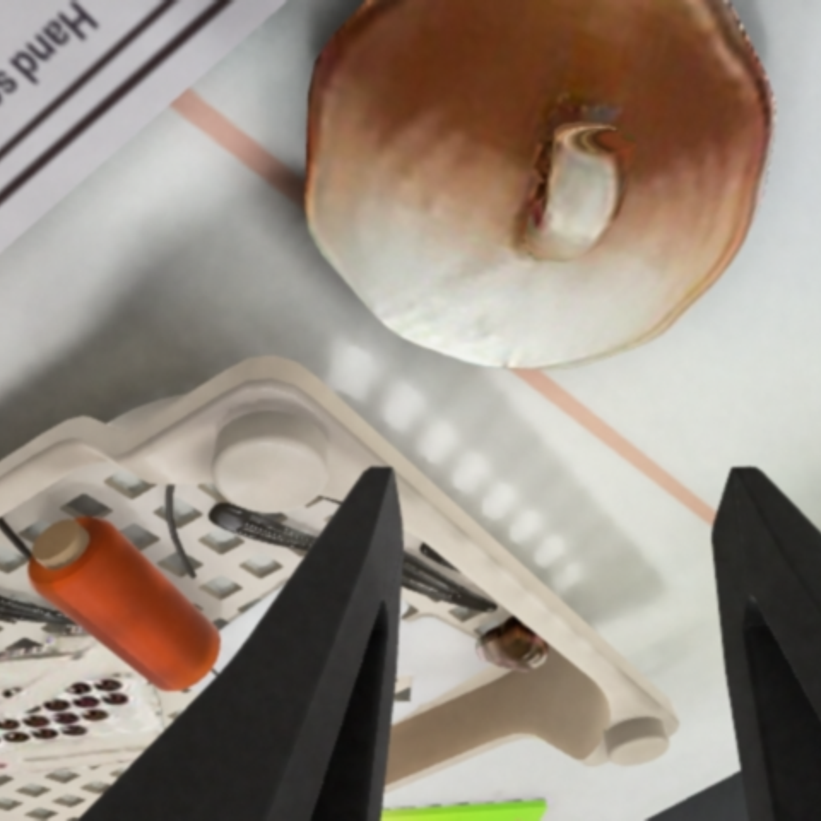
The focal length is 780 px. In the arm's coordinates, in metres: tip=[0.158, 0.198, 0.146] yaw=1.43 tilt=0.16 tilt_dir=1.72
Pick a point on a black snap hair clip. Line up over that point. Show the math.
Black snap hair clip: pixel (11, 608)
Going straight down, the gripper lands at: (501, 276)
Error right in the picture: about -0.124 m
Error up in the picture: about -0.097 m
Picture right, in the arm's axes = (cos(yaw), sin(yaw)) = (cos(1.43), sin(1.43)) = (0.140, 0.990)
Picture up, in the arm's axes = (-sin(yaw), cos(yaw)) = (-0.990, 0.140)
Move = error right * picture right + error up * picture up = -0.124 * (0.140, 0.990) + (-0.097) * (-0.990, 0.140) = (0.079, -0.136) m
Goal = tip + move = (0.158, 0.198) + (0.079, -0.136) = (0.237, 0.062) m
Distance to move = sqrt(0.079^2 + (-0.136)^2) = 0.157 m
Lined up already (within 0.02 m)? 0.157 >= 0.02, so no
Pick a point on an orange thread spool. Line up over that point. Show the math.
Orange thread spool: pixel (151, 606)
Going straight down, the gripper lands at: (501, 276)
Error right in the picture: about -0.084 m
Error up in the picture: about -0.087 m
Picture right, in the arm's axes = (cos(yaw), sin(yaw)) = (cos(1.43), sin(1.43)) = (0.140, 0.990)
Picture up, in the arm's axes = (-sin(yaw), cos(yaw)) = (-0.990, 0.140)
Move = error right * picture right + error up * picture up = -0.084 * (0.140, 0.990) + (-0.087) * (-0.990, 0.140) = (0.074, -0.095) m
Goal = tip + move = (0.158, 0.198) + (0.074, -0.095) = (0.232, 0.103) m
Distance to move = sqrt(0.074^2 + (-0.095)^2) = 0.120 m
Lined up already (within 0.02 m)? 0.120 >= 0.02, so no
